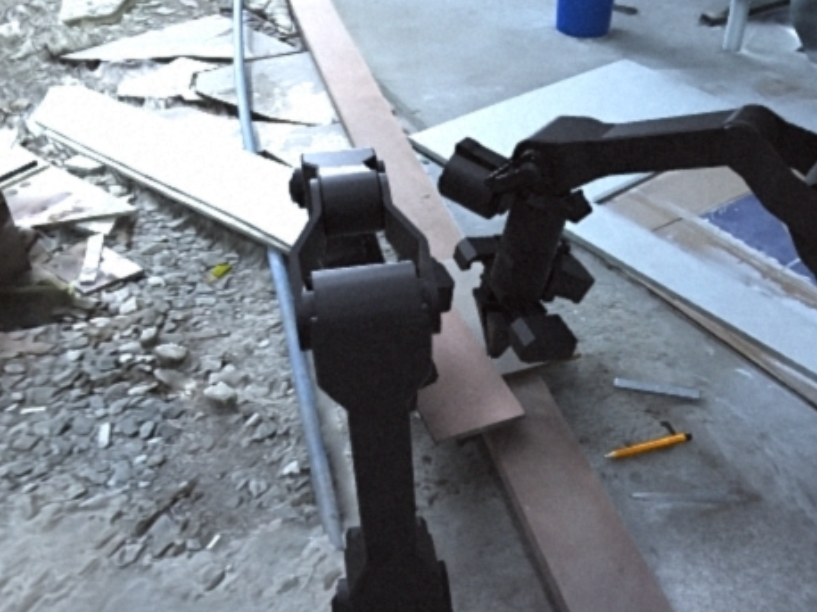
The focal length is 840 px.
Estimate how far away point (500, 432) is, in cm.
88.4
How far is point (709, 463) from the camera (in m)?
0.896
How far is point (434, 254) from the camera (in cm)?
113.9
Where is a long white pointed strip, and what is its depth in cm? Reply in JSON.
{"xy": [257, 184], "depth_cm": 125.2}
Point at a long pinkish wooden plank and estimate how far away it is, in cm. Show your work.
Pixel: (610, 575)
Edges: (537, 558), (620, 516)
Size in pixels = sqrt((620 - 537)^2 + (558 - 516)^2) = 93 px
Physical size ≈ 9.1 cm
Distance from the camera = focal length * physical size / size in pixels = 840 * 9.1 / 93 = 82.2 cm
